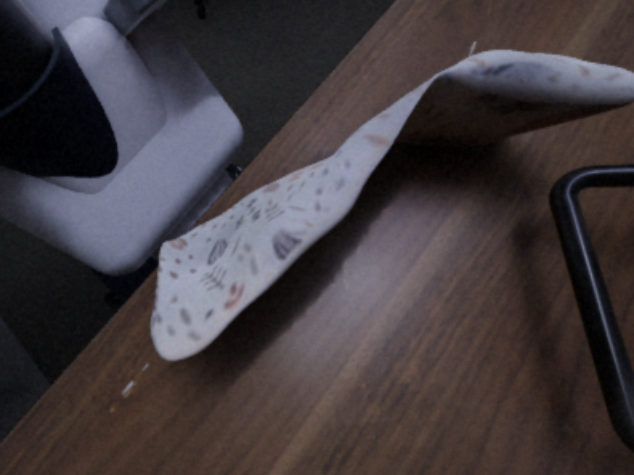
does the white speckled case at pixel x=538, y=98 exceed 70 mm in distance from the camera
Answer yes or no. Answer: yes
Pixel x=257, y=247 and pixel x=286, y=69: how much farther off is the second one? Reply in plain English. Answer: Around 1306 mm, I think.
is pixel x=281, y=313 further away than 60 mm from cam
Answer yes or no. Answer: yes
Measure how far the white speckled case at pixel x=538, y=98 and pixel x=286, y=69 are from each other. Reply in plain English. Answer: Straight line: 1500 mm.
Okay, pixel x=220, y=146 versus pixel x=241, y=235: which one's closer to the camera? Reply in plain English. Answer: Pixel x=241, y=235 is closer.
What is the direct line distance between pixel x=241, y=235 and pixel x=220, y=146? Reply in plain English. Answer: About 370 mm apart.
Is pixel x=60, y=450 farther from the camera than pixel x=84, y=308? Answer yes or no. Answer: no
